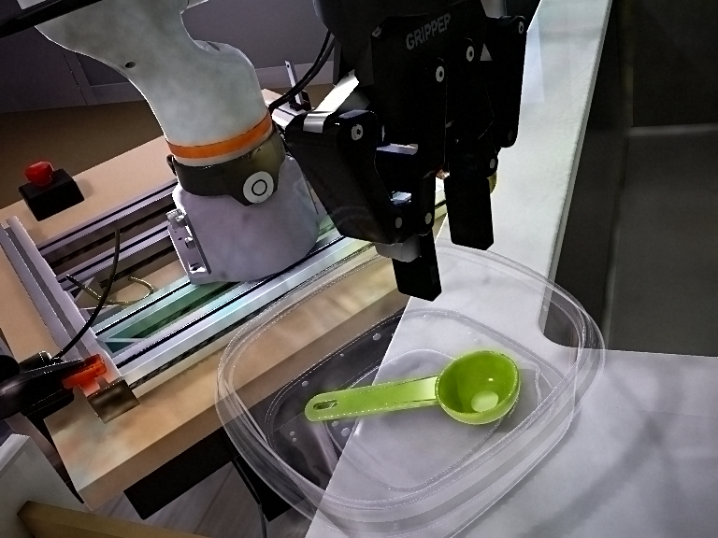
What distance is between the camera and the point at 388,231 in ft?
0.879

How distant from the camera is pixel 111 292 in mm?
889

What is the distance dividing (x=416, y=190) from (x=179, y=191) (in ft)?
1.877

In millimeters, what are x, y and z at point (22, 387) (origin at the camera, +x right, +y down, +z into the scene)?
(-323, 113, 669)

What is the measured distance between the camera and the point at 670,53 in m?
0.943

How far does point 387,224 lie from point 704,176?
2.540 ft

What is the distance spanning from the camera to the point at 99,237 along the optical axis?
3.172 ft

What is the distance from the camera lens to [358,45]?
25.0 cm

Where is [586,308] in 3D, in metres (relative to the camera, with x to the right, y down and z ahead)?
(0.202, 0.035, 0.618)

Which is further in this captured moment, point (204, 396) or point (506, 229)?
point (204, 396)

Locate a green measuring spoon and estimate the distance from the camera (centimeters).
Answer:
[465, 381], 36.6 centimeters

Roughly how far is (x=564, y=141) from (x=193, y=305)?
1.514 ft

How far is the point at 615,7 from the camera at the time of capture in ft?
3.016

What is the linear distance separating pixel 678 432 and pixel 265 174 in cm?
50.8

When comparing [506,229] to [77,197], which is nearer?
[506,229]

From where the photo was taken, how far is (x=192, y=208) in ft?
2.463

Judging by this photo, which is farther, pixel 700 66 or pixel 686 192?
pixel 700 66

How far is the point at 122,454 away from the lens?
66.1 centimetres
